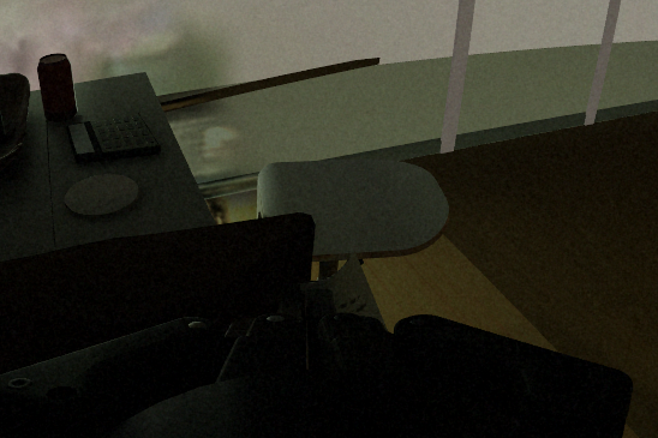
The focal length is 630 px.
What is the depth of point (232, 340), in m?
0.152
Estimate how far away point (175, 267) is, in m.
0.195
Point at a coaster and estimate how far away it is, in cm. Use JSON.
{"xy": [88, 196], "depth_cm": 91.7}
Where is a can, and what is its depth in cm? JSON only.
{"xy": [55, 102], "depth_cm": 111.5}
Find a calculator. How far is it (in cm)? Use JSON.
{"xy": [118, 142], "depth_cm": 104.5}
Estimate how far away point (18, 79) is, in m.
1.182
